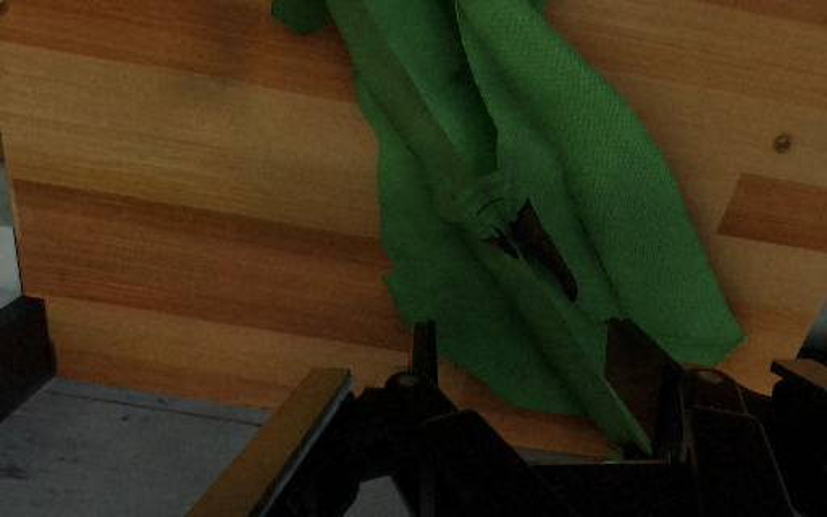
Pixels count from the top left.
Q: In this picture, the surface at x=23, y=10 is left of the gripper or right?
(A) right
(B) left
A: B
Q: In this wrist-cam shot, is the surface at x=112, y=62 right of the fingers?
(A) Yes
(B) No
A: B
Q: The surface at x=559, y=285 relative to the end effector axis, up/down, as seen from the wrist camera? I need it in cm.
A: Up 0.8cm.
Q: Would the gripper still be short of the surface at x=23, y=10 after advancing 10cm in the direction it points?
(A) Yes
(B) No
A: B
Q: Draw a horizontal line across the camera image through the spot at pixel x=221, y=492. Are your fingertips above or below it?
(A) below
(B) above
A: B
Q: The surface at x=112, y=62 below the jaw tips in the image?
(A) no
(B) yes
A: A
